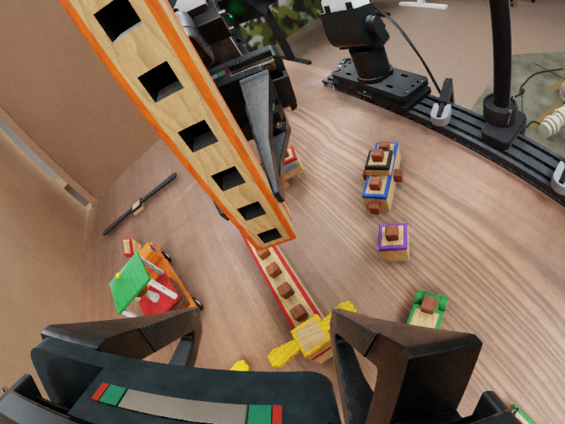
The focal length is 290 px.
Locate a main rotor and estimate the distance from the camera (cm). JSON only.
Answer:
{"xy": [136, 209], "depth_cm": 62.1}

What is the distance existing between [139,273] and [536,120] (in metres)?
1.768

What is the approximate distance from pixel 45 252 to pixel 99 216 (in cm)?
23.9

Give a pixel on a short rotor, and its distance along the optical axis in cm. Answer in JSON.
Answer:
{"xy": [317, 340], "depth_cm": 24.6}

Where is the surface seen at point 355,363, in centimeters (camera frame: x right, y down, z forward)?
(3.0, 6.2, 10.5)

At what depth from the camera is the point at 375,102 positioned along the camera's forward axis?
48.1cm

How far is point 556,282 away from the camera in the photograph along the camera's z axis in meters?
0.198

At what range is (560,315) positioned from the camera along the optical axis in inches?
7.04

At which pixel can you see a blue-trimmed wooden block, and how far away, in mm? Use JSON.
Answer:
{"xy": [375, 190], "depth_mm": 336}

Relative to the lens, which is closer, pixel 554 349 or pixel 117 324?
pixel 117 324

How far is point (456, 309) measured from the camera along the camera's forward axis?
24.4cm

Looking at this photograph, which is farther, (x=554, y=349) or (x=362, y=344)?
(x=554, y=349)

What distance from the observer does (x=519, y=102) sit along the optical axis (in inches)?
46.00

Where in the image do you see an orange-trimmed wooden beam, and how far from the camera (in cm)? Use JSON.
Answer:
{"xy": [139, 44], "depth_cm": 8.5}

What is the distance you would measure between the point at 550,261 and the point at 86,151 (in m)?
1.075

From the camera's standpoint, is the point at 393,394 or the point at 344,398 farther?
the point at 344,398

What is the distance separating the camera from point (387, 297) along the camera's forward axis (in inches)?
11.30

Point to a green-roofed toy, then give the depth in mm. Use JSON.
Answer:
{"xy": [134, 271], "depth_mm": 309}

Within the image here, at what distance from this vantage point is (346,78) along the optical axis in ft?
1.631

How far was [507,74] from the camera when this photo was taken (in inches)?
9.88

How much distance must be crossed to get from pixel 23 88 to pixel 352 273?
0.954 meters

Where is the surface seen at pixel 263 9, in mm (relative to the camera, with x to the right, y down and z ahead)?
(-17, -192, 227)
